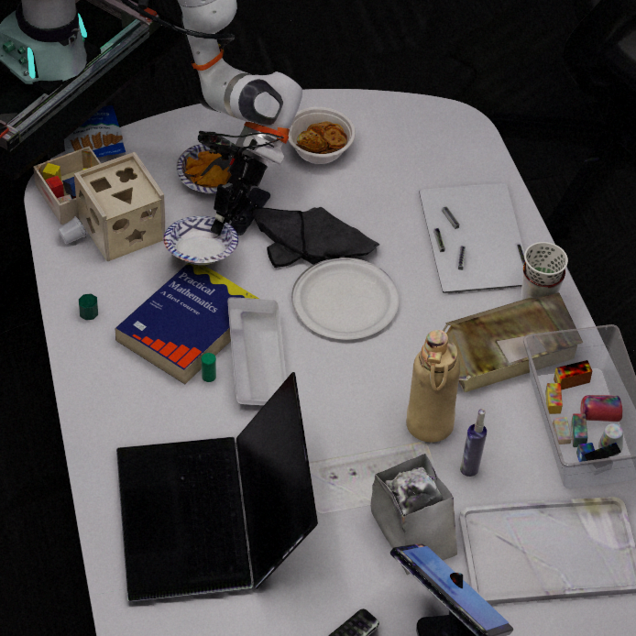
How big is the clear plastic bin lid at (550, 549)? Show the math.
True span ~ 33.0 cm
Opposite edges: (464, 556), (635, 543)
Span in pixels = sqrt((635 - 464)**2 + (556 - 543)**2) = 171 px
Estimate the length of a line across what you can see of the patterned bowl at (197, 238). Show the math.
True span ~ 15.0 cm
Opposite edges: (164, 240), (238, 240)
Span in pixels = 238 - 164 = 74 px
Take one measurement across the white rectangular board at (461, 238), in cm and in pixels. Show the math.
True span ~ 19.6 cm
Opposite edges: (430, 241), (519, 233)
Span in pixels = sqrt((519 - 430)**2 + (241 - 233)**2) = 89 px
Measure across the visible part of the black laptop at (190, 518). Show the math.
True span ~ 22.8 cm
Opposite edges: (121, 525), (243, 513)
Span in pixels = sqrt((243 - 121)**2 + (525 - 513)**2) = 123 px
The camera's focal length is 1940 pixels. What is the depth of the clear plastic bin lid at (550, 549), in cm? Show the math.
Depth = focal length * true span / span in pixels = 1940 * 33.0 / 171 = 374.4 cm
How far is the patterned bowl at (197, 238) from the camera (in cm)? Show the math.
Depth = focal length * true span / span in pixels = 1940 * 15.0 / 74 = 393.2 cm
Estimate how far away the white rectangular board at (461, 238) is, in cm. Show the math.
Depth = focal length * true span / span in pixels = 1940 * 19.6 / 89 = 427.2 cm
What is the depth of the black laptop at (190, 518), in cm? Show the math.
Depth = focal length * true span / span in pixels = 1940 * 22.8 / 123 = 359.6 cm
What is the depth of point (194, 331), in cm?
389.9
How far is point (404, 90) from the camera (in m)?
5.572
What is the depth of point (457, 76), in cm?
562.9
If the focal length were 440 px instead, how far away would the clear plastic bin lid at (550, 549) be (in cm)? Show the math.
Depth = focal length * true span / span in pixels = 440 * 33.0 / 171 = 84.9 cm
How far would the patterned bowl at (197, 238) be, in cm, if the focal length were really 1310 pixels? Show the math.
Depth = focal length * true span / span in pixels = 1310 * 15.0 / 74 = 265.5 cm
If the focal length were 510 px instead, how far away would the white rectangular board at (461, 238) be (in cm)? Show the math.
Depth = focal length * true span / span in pixels = 510 * 19.6 / 89 = 112.3 cm
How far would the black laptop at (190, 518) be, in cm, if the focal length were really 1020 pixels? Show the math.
Depth = focal length * true span / span in pixels = 1020 * 22.8 / 123 = 189.1 cm
